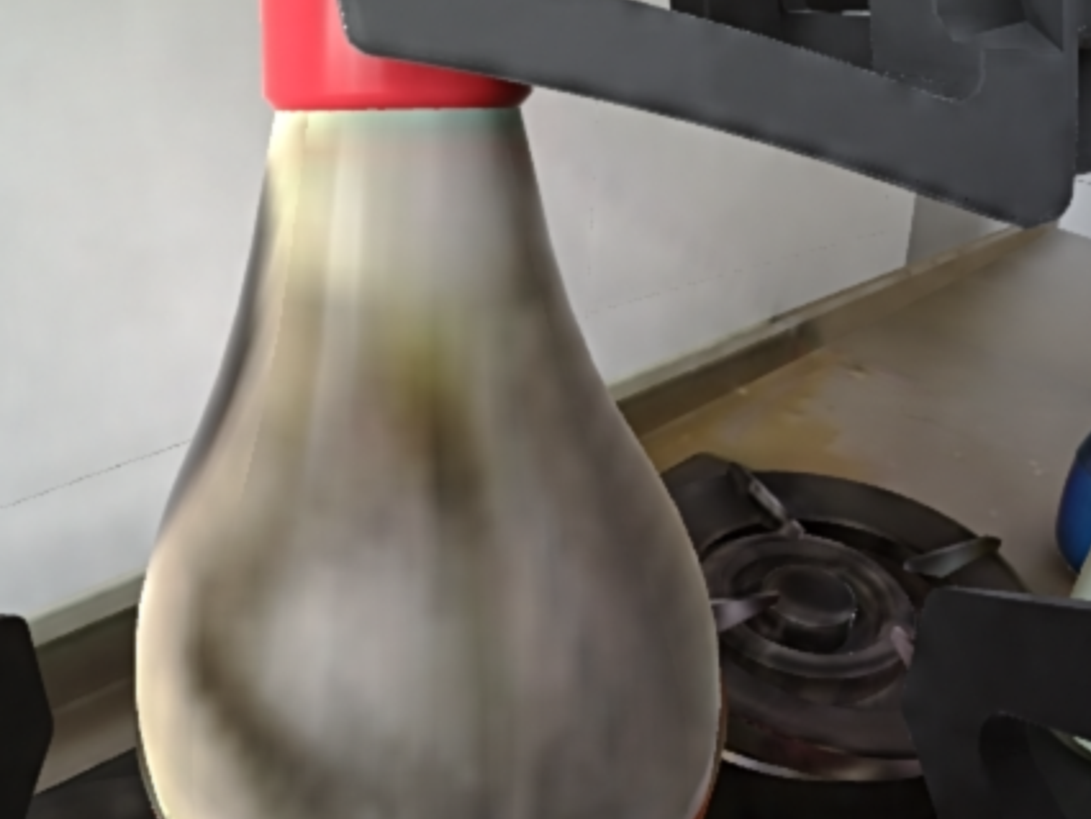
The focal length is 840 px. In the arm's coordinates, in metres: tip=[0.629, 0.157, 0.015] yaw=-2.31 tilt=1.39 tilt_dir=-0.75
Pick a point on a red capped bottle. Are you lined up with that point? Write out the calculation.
Red capped bottle: pixel (442, 625)
Going straight down, the gripper lands at: (472, 782)
Gap right in the image ~ -0.003 m
Gap up in the image ~ 0.008 m
Image right, in the arm's axes = (cos(yaw), sin(yaw)) = (cos(-2.31), sin(-2.31)) = (-0.674, -0.739)
Image up, in the arm's axes = (-sin(yaw), cos(yaw)) = (0.739, -0.674)
Move = gap right * image right + gap up * image up = -0.003 * (-0.674, -0.739) + 0.008 * (0.739, -0.674) = (0.008, -0.003) m
New position = tip + move = (0.629, 0.157) + (0.008, -0.003) = (0.637, 0.154) m
Distance to move = sqrt(0.008**2 + (-0.003)**2) = 0.009 m
Lined up (within 0.02 m)? 0.009 < 0.02, so yes
